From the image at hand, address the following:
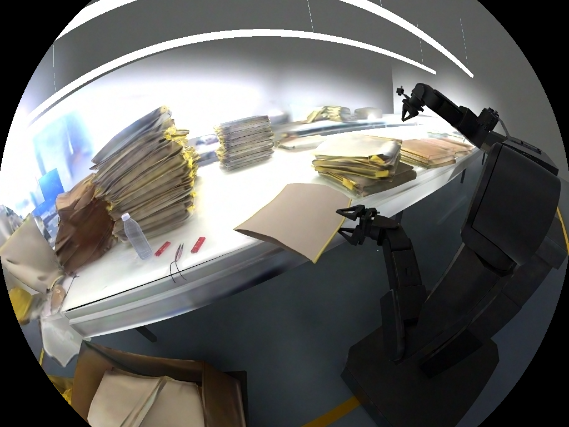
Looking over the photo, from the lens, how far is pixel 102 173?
0.538 m

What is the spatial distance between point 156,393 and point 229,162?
1.335 meters

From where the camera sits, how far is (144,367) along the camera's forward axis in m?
0.530

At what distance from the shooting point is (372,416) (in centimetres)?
45.5

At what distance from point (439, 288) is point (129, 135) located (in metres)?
1.012

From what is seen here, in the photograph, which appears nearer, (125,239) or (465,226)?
(465,226)

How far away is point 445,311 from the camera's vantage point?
8.10 inches

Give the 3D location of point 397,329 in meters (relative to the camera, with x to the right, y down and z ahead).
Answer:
(0.234, 0.242, 0.317)

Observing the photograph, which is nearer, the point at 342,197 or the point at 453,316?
the point at 453,316

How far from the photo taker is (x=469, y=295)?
0.169m

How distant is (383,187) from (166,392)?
1143mm

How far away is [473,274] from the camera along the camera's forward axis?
0.544 feet

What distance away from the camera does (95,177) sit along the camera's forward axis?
1.684ft

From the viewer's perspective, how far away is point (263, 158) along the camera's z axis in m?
1.418

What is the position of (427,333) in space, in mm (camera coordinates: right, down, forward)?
(248, 209, 238)

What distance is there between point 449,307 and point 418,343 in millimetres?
113

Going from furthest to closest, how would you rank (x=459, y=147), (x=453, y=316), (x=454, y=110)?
(x=459, y=147)
(x=454, y=110)
(x=453, y=316)

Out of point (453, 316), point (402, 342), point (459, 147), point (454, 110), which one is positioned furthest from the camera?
point (459, 147)

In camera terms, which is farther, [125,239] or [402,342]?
[125,239]

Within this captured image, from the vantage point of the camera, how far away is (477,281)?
0.157 meters

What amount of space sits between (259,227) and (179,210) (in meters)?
0.396

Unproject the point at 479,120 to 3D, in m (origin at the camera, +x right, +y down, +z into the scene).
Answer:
(0.369, -0.175, 0.214)

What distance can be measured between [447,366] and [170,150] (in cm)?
128.3
